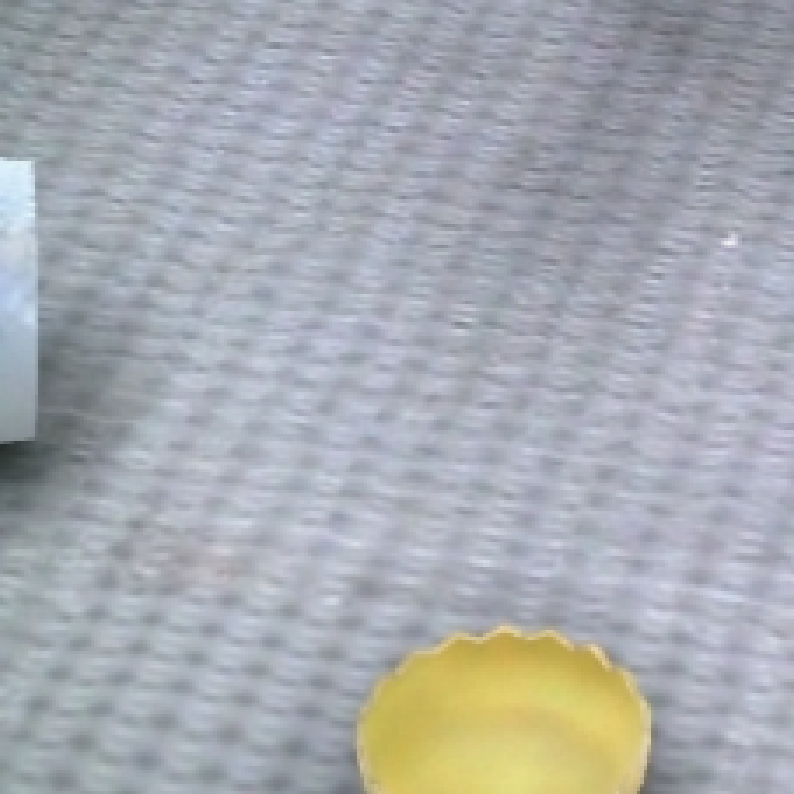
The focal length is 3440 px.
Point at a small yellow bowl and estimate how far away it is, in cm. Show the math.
Pixel: (512, 785)
Opposite edges: (357, 752), (650, 752)
Size in the image = 650 − 357 = 293 px
Real size ≈ 4.8 cm
Depth = focal length × real size / size in the image = 3440 × 4.8 / 293 = 56.4 cm
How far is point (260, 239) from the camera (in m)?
0.702
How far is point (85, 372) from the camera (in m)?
0.666
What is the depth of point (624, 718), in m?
0.573
